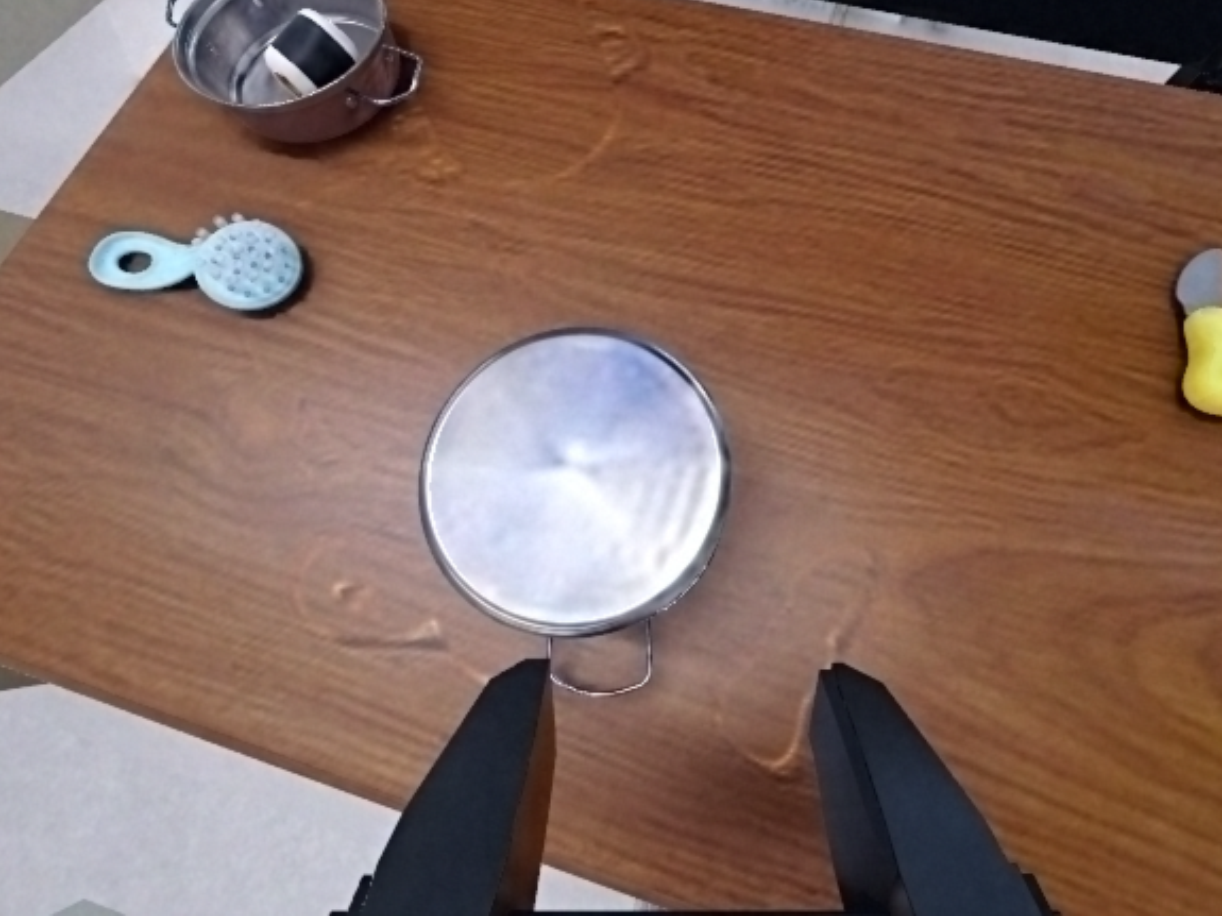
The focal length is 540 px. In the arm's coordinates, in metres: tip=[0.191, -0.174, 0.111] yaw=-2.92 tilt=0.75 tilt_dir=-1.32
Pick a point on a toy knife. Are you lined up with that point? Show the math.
Toy knife: pixel (1214, 372)
Going straight down, the gripper lands at: (681, 642)
Error right in the picture ≈ 0.208 m
Error up in the picture ≈ 0.100 m
Picture right, in the arm's axes = (cos(yaw), sin(yaw)) = (cos(-2.92), sin(-2.92)) = (-0.976, -0.220)
Picture up, in the arm's axes = (-sin(yaw), cos(yaw)) = (0.220, -0.976)
Move = error right · picture right + error up · picture up = 0.208 · (-0.976, -0.220) + 0.100 · (0.220, -0.976) = (-0.181, -0.143) m
New position = tip + move = (0.191, -0.174) + (-0.181, -0.143) = (0.010, -0.317) m
Distance to move = √((-0.181)² + (-0.143)²) = 0.231 m
Lined up (within 0.02 m)? 0.231 ≥ 0.02, so no
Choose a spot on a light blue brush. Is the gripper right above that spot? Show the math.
Light blue brush: pixel (262, 251)
Going straight down, the gripper lands at: (681, 642)
Error right in the picture ≈ -0.184 m
Error up in the picture ≈ 0.159 m
Picture right, in the arm's axes = (cos(yaw), sin(yaw)) = (cos(-2.92), sin(-2.92)) = (-0.976, -0.220)
Picture up, in the arm's axes = (-sin(yaw), cos(yaw)) = (0.220, -0.976)
Move = error right · picture right + error up · picture up = -0.184 · (-0.976, -0.220) + 0.159 · (0.220, -0.976) = (0.215, -0.115) m
New position = tip + move = (0.191, -0.174) + (0.215, -0.115) = (0.406, -0.289) m
Distance to move = √(0.215² + (-0.115)²) = 0.244 m
Lined up (within 0.02 m)? 0.244 ≥ 0.02, so no
